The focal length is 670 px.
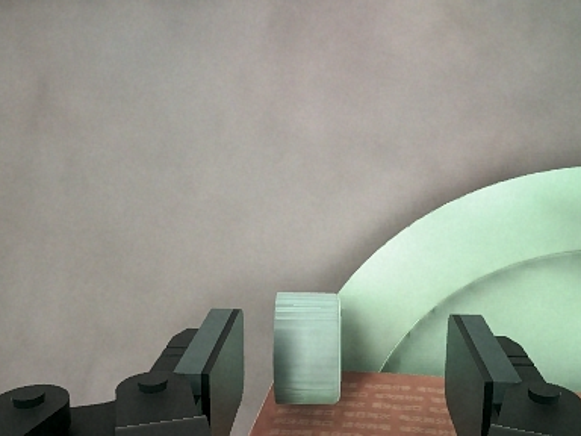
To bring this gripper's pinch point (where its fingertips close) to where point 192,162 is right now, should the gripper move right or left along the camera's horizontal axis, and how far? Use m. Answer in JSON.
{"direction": "left", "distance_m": 0.042}

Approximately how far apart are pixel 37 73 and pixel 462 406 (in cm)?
16.1

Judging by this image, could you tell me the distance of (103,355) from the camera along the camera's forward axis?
0.229m

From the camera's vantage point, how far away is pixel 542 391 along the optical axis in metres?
0.107

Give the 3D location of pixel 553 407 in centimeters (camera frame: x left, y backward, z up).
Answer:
(-4.1, -10.4, -3.0)

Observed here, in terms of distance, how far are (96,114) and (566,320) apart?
6.04 inches

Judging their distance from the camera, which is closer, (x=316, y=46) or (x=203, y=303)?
(x=316, y=46)

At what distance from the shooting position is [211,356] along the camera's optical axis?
0.415 ft

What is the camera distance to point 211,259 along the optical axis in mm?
213

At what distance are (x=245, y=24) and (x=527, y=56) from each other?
79 millimetres

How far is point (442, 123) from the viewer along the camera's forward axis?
0.615 ft

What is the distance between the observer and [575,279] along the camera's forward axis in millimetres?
186

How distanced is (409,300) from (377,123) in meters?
0.051

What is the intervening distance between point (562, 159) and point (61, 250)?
158 mm

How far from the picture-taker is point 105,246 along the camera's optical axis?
220mm

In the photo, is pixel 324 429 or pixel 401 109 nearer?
pixel 324 429

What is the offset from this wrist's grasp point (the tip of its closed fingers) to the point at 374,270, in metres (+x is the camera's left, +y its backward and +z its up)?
(-0.011, -0.033, 0.017)

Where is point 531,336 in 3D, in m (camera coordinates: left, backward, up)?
(-0.070, -0.192, -0.034)

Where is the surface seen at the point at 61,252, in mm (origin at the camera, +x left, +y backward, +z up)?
(75, -225, -11)

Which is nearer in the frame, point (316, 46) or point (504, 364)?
point (504, 364)

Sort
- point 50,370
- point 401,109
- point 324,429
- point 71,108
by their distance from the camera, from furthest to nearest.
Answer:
point 50,370, point 71,108, point 401,109, point 324,429

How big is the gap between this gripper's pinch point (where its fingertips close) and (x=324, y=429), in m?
0.025

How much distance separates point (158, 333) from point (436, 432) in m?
0.100

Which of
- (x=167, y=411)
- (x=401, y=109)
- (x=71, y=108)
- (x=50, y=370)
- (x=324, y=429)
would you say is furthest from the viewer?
(x=50, y=370)

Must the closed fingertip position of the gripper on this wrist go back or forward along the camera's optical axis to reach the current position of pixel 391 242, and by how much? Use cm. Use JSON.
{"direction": "forward", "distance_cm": 3.1}

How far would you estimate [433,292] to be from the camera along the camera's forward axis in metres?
0.183

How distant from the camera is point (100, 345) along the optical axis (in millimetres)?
229
